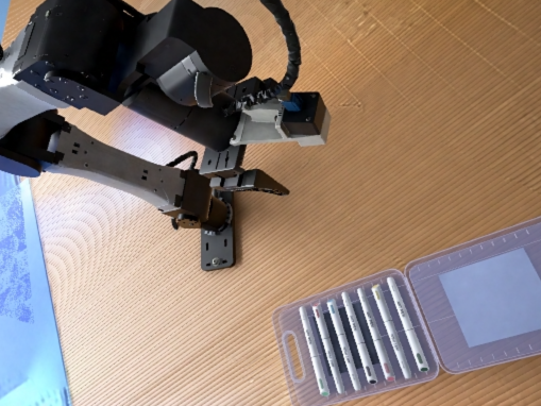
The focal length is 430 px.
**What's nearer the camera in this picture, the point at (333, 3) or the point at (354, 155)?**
point at (354, 155)

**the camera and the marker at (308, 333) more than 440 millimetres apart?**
yes

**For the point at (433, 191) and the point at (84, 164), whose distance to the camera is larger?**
point at (433, 191)

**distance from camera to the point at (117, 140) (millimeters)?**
1021

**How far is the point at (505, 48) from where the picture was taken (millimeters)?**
671

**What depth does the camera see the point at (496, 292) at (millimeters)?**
565

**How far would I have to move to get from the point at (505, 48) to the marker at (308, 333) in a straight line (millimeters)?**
524

